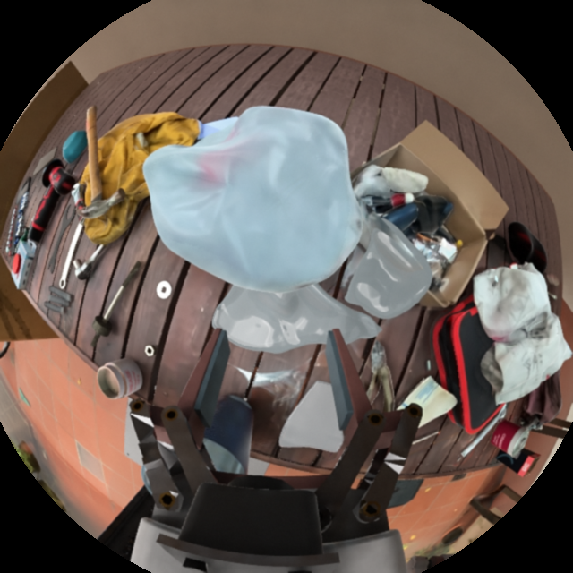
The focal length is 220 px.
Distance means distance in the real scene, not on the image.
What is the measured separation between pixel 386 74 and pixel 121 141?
2.223ft

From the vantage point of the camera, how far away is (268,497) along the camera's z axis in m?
0.027

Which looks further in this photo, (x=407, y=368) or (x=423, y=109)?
(x=423, y=109)

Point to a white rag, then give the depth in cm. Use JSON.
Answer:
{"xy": [503, 306], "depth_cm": 19.8}

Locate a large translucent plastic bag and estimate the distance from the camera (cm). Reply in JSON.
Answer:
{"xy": [272, 184], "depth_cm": 13.6}

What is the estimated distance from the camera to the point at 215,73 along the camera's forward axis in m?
0.343

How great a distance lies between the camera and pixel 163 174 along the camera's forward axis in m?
0.143

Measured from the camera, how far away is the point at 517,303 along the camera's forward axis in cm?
17.6

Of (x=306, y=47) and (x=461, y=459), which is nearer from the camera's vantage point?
(x=461, y=459)

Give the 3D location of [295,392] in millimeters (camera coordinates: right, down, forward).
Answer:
(13, 146, 275)

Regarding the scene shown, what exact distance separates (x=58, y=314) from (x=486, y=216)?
2.707 ft

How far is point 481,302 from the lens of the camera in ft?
0.714

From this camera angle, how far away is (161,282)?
0.287m

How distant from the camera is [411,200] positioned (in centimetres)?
23.2

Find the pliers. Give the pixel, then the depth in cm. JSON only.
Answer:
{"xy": [377, 352], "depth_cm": 26.2}

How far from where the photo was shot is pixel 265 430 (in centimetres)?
26.9

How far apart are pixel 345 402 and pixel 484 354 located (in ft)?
0.973

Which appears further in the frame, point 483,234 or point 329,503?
point 483,234

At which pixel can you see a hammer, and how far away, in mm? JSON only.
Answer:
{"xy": [93, 156], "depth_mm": 217}

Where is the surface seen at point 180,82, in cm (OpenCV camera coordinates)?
(-27.7, -53.2, 34.2)

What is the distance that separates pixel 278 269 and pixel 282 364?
16.1 cm
